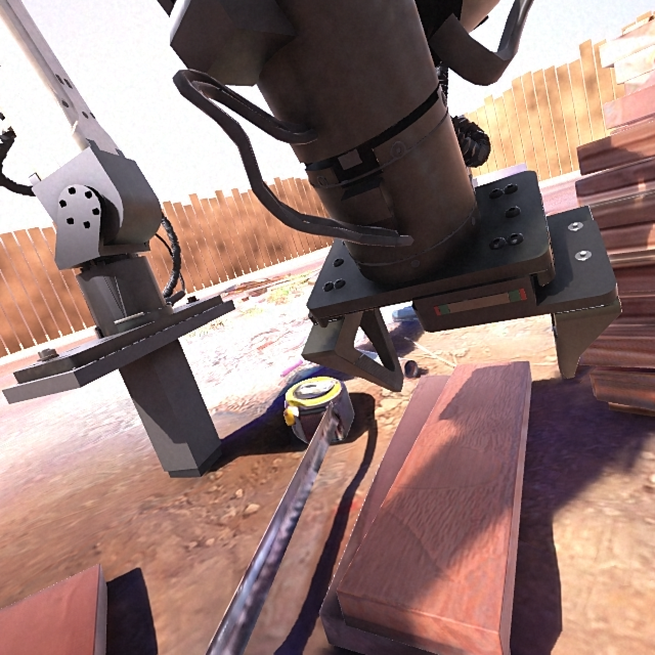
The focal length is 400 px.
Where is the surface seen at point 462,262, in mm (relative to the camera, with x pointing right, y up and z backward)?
(52, 25, -153)

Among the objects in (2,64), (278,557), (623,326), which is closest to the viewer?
(278,557)

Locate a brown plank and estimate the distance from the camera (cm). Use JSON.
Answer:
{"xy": [463, 601], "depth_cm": 14.3}

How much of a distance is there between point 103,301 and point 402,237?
0.974 feet

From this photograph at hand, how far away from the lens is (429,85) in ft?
0.420

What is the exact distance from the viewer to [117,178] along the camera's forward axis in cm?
32.6

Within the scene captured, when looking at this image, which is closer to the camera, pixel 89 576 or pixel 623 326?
pixel 89 576

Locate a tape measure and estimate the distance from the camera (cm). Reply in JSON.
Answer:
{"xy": [325, 423], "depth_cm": 33.7}

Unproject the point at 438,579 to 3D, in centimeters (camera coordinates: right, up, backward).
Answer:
(4.3, -9.7, -15.4)

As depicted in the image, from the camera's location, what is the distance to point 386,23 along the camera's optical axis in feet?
0.369

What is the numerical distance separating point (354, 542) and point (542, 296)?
154 mm

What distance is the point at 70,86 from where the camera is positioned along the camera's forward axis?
0.336 m

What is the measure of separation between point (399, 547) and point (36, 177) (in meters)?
0.374

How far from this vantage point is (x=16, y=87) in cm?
31.4

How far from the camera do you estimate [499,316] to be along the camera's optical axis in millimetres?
155

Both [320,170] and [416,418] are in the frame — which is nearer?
[320,170]

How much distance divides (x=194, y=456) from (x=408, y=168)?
1.116ft

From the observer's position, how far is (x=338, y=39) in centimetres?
11.1

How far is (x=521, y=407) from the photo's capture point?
0.268m
